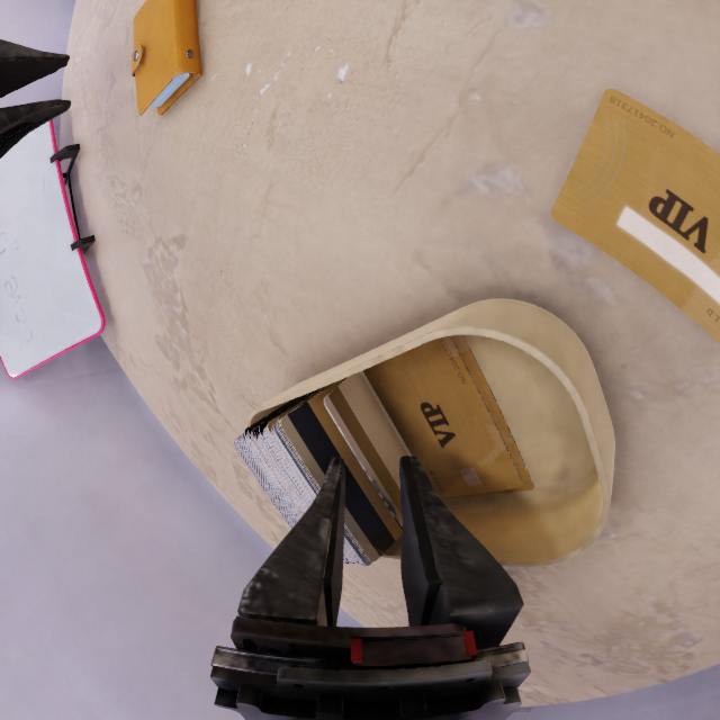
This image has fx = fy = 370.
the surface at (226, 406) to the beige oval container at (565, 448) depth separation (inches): 7
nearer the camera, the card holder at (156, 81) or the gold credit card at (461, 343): gold credit card
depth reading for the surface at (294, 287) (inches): 8
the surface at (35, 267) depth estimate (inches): 16
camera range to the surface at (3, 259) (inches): 16
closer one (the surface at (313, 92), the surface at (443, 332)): surface at (443, 332)
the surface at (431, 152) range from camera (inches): 5
